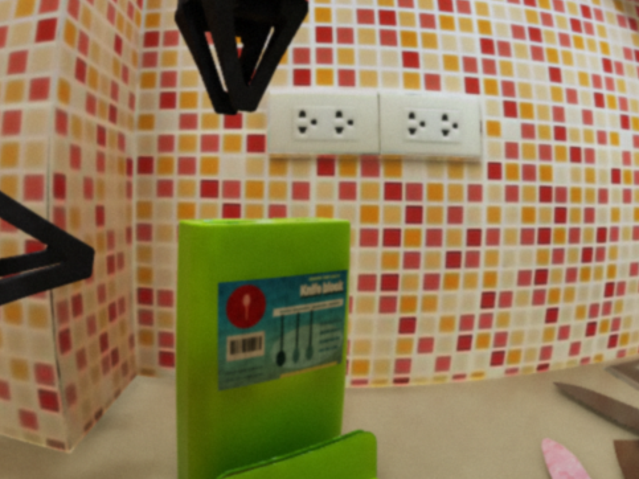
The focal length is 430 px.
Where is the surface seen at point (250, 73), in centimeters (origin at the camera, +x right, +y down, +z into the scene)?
(-4.4, -11.0, 26.6)

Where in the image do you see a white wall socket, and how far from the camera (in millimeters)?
(435,138), 452 millimeters

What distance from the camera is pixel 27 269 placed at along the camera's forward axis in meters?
0.220

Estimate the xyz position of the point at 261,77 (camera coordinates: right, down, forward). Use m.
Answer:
(-0.033, -0.097, 0.243)

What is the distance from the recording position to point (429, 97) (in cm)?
44.7

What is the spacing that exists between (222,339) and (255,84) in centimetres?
15.7

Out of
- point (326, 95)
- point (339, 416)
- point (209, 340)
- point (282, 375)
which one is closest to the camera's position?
point (209, 340)

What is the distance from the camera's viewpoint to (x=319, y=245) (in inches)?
11.45

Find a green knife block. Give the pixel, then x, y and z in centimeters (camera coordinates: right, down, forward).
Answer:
[248, 424], at (-4.5, 12.7, 27.3)

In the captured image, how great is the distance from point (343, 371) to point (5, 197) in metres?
0.258

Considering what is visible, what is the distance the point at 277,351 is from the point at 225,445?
0.246ft

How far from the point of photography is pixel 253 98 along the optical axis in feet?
0.800

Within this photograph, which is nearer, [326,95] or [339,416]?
[339,416]

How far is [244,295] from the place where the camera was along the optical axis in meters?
0.260

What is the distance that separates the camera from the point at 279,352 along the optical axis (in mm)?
281

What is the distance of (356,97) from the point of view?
1.450 feet

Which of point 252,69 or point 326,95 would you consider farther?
point 326,95

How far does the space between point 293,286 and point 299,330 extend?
32mm

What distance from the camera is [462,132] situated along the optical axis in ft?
1.487
